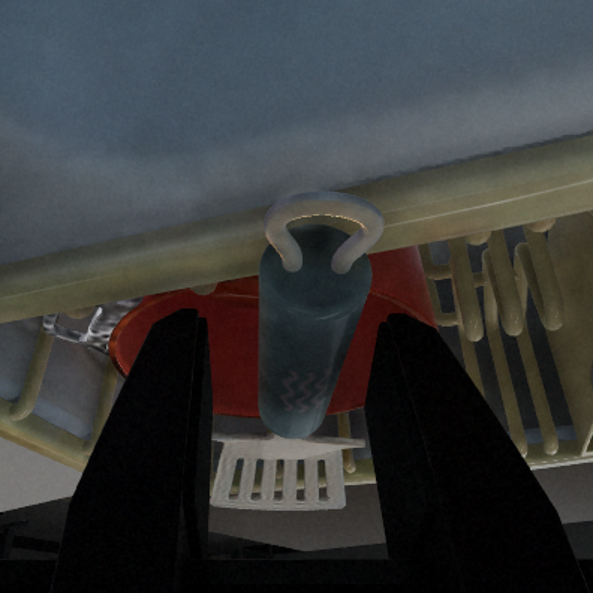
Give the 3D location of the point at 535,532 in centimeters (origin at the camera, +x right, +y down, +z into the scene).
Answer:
(2.7, 2.7, 6.8)

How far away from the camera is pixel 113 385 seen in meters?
0.183

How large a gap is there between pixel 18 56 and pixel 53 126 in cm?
1.2

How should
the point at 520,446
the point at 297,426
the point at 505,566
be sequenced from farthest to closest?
the point at 520,446, the point at 297,426, the point at 505,566

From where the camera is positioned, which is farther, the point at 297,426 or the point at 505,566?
the point at 297,426

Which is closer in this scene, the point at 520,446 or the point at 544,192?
the point at 544,192

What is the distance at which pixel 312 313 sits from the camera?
0.231ft

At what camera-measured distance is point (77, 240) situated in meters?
0.089

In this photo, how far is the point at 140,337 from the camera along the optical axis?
167 millimetres

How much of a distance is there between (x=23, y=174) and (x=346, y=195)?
4.7cm

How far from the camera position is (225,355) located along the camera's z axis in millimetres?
194

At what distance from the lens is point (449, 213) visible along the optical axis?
7.7 centimetres

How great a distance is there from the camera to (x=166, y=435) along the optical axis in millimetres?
75

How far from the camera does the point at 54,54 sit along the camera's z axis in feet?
0.277

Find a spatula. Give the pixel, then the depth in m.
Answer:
(313, 337), 0.075 m

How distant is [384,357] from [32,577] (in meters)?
0.059

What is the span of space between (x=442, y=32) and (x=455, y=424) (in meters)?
0.053

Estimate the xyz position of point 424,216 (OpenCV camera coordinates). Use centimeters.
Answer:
(1.7, -1.1, 7.7)
